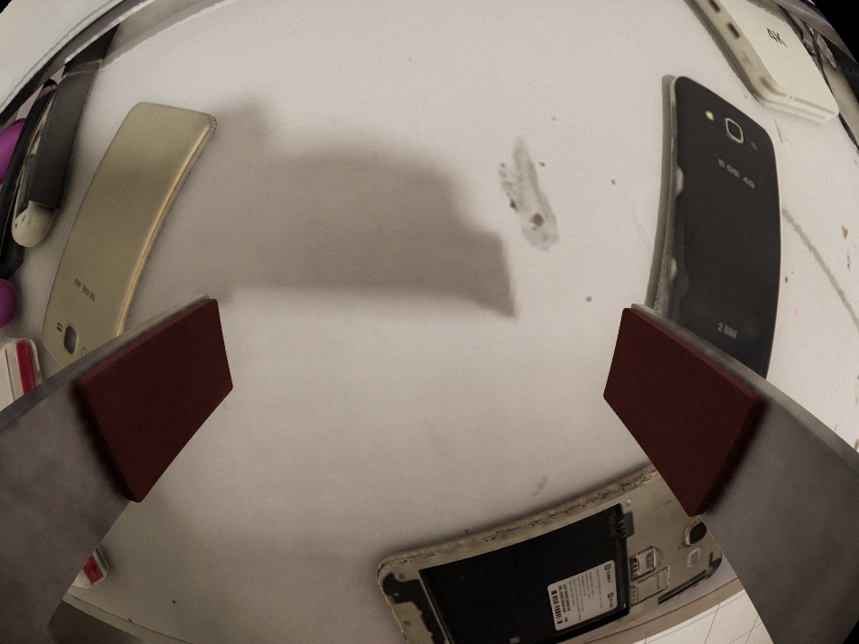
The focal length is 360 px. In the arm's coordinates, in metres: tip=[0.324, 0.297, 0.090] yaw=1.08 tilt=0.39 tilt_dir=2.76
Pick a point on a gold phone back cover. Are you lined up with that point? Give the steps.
Gold phone back cover: pixel (102, 307)
Spot straight below the gripper: (425, 346)
Gap right in the picture: about -0.153 m
Gap up in the picture: about 0.015 m
Picture right, in the arm's axes = (cos(yaw), sin(yaw)) = (cos(1.08), sin(1.08)) = (0.471, 0.882)
Picture up, in the arm's axes = (-sin(yaw), cos(yaw)) = (-0.882, 0.471)
Move = gap right * picture right + gap up * picture up = -0.153 * (0.471, 0.882) + 0.015 * (-0.882, 0.471) = (-0.085, -0.128) m
Goal = tip + move = (0.324, 0.297) + (-0.085, -0.128) = (0.239, 0.169) m
Length of the move = sqrt((-0.085)^2 + (-0.128)^2) = 0.154 m
Lined up (within 0.02 m)? 0.154 >= 0.02, so no
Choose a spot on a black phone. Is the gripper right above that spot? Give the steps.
Black phone: pixel (718, 204)
Spot straight below the gripper: (425, 346)
Gap right in the picture: about 0.121 m
Gap up in the picture: about 0.060 m
Picture right, in the arm's axes = (cos(yaw), sin(yaw)) = (cos(1.08), sin(1.08)) = (0.471, 0.882)
Picture up, in the arm's axes = (-sin(yaw), cos(yaw)) = (-0.882, 0.471)
Move = gap right * picture right + gap up * picture up = 0.121 * (0.471, 0.882) + 0.060 * (-0.882, 0.471) = (0.004, 0.135) m
Goal = tip + move = (0.324, 0.297) + (0.004, 0.135) = (0.328, 0.432) m
Length of the move = sqrt(0.004^2 + 0.135^2) = 0.135 m
Lined up (within 0.02 m)? 0.135 >= 0.02, so no
